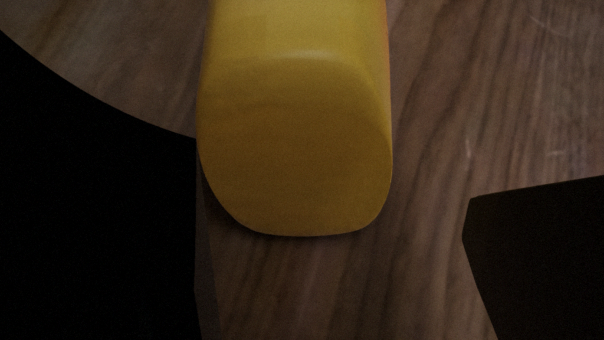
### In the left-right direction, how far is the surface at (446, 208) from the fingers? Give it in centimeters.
For the surface at (446, 208): 5.6cm right.

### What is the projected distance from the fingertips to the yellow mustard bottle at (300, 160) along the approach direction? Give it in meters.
The yellow mustard bottle at (300, 160): 0.031m.

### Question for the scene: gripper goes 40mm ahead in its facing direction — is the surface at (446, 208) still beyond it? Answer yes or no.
Yes

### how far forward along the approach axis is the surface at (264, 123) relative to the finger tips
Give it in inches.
The surface at (264, 123): 1.0in.

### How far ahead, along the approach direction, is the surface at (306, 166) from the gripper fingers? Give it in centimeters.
Still 3.3cm.

